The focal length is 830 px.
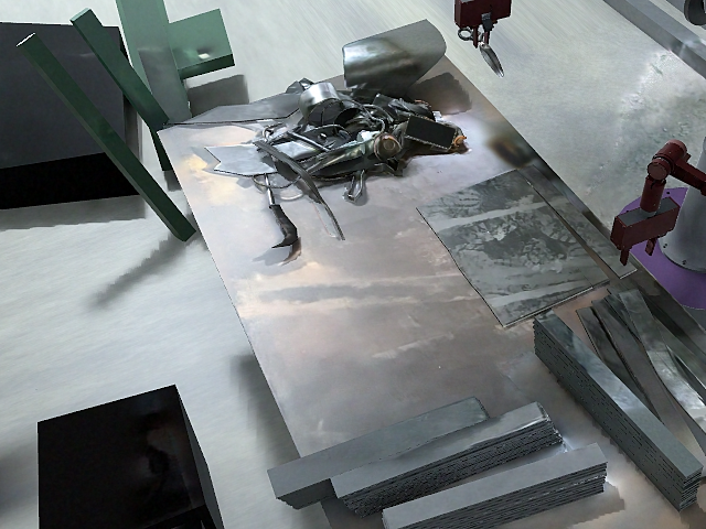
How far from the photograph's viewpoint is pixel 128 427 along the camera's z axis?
2.21m

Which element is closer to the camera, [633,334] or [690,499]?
[690,499]

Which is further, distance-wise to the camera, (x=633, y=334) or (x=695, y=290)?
(x=695, y=290)

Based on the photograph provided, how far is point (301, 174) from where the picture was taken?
8.108ft

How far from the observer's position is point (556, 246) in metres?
2.26

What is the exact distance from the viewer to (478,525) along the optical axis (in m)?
1.73

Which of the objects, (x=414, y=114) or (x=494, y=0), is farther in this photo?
(x=414, y=114)

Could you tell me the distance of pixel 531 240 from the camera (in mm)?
2283

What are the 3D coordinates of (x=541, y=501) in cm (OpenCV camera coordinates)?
(39.6, 50.1, 174.8)

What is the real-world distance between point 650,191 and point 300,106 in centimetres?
117.0

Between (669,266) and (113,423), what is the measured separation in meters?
1.77

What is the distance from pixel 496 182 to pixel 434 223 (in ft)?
0.82

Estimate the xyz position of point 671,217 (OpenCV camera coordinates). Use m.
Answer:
(0.794, -0.117, 2.070)

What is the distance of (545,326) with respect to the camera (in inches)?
75.73

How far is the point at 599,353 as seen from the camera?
2016mm

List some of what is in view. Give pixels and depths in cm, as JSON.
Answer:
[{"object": "mottled grey sheet", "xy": [545, 273], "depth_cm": 219.9}, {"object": "dark grey strip", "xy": [649, 380], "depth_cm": 195.0}, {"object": "black phone", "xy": [438, 137], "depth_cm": 256.3}]

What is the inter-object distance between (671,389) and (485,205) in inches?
29.40

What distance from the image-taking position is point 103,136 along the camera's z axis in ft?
9.99
